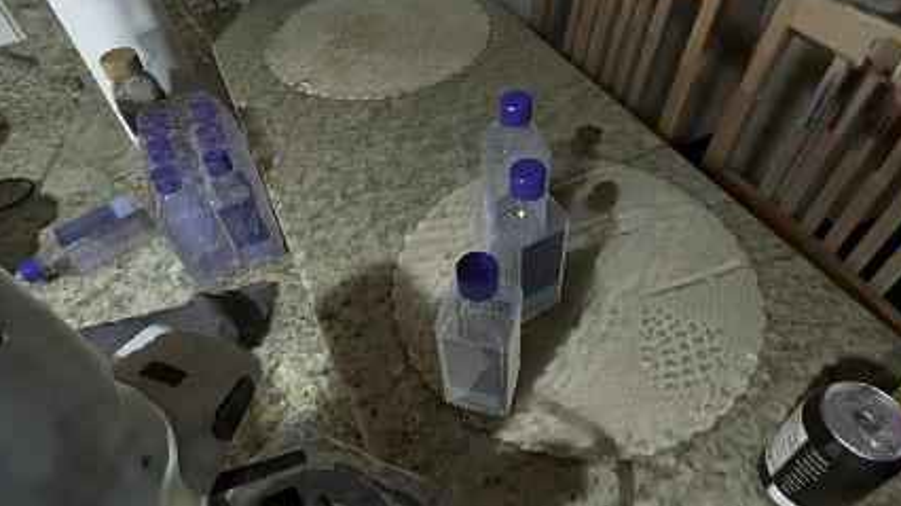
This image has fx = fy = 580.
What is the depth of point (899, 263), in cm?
80.6
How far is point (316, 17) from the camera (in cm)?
104.9
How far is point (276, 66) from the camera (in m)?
0.946
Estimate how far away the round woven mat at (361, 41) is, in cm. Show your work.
Actual span ≈ 38.5 cm
Opposite edges: (264, 51), (490, 29)
Apparent span = √((490 − 264)² + (51 − 29)²) = 227 px
Depth = focal length × actual span ÷ apparent span = 580 × 38.5 ÷ 227 = 98.4 cm
